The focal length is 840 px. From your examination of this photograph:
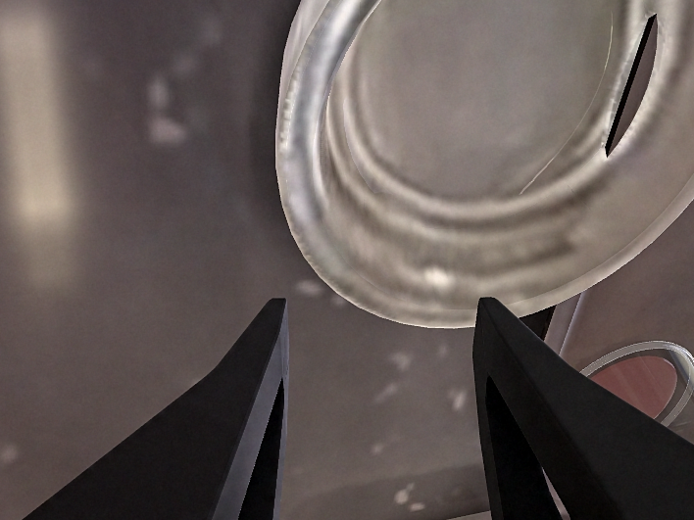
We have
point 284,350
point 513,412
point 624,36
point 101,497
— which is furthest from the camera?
point 624,36

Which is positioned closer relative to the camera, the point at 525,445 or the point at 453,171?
the point at 525,445

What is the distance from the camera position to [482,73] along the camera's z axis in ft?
0.611

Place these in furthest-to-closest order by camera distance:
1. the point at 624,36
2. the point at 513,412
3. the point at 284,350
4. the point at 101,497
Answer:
the point at 624,36
the point at 284,350
the point at 513,412
the point at 101,497

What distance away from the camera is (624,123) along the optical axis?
19.6cm

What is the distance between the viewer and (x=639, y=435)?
0.099m

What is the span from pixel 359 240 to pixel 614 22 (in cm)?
7.5

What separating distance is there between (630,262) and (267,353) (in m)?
0.156

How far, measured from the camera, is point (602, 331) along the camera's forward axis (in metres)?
0.262

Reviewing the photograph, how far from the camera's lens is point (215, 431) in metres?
0.100

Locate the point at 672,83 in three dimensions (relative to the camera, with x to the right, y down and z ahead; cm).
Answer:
(7.2, -3.9, 18.6)

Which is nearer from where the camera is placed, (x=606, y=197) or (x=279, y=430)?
(x=279, y=430)

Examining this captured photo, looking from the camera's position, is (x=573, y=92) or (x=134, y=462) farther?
(x=573, y=92)

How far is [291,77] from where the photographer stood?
0.145 m

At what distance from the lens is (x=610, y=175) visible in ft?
0.656

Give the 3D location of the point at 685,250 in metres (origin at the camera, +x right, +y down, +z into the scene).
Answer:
(0.101, -0.003, 0.251)

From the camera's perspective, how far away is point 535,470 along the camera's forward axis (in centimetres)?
13.7

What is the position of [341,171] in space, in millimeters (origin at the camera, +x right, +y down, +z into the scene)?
(-1, -19, 182)

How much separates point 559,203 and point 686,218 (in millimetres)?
60

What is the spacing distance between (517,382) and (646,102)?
0.326ft

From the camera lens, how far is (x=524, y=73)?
19.0cm

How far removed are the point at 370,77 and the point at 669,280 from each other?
0.131 m

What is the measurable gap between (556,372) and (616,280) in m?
0.142
